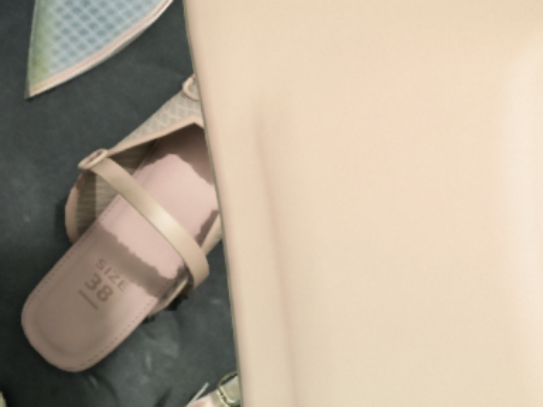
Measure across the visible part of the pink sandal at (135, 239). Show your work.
Real size ≈ 9.1 cm
Opposite edges: (77, 165), (180, 296)
Apparent size = √((180 − 77)² + (296 − 165)²) = 167 px
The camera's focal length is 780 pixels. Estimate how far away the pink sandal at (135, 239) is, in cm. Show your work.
Distance = focal length × real size / apparent size = 780 × 9.1 / 167 = 42.5 cm
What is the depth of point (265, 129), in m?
0.14
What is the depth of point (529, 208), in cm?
13.6
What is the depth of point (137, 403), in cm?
47.3
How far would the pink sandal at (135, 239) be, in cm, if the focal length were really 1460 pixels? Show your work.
Distance = focal length × real size / apparent size = 1460 × 9.1 / 167 = 79.6 cm
